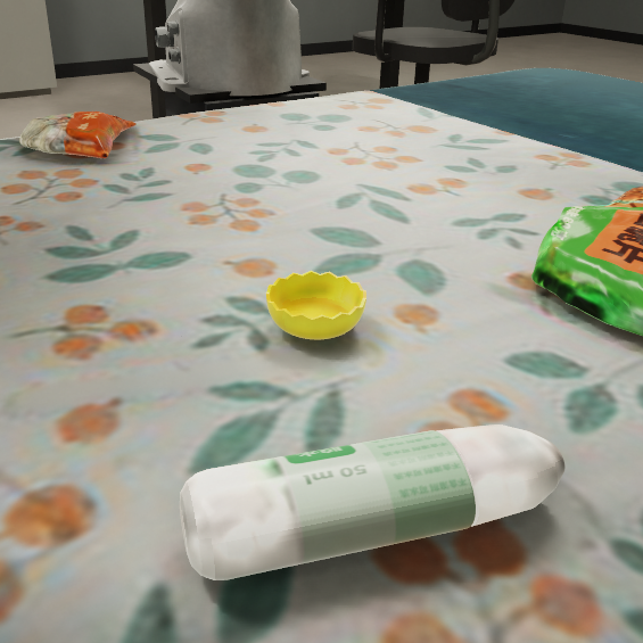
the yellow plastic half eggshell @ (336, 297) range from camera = 36.3 cm
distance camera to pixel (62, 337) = 33.9 cm
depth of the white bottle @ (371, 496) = 21.5 cm
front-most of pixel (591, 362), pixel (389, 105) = pixel (591, 362)
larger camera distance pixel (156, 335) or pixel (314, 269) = pixel (314, 269)
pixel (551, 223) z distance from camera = 48.6 cm
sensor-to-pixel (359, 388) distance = 30.9 cm
